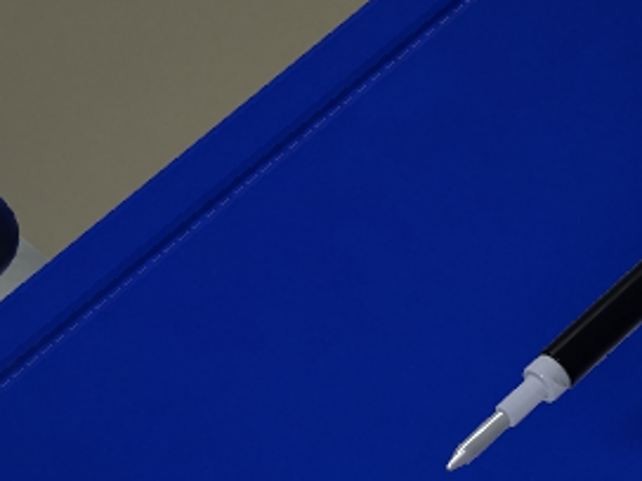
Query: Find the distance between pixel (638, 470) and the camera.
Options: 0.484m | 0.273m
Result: 0.484m
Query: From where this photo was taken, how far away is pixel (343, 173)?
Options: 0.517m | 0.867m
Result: 0.517m
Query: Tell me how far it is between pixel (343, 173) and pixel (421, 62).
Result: 0.022m
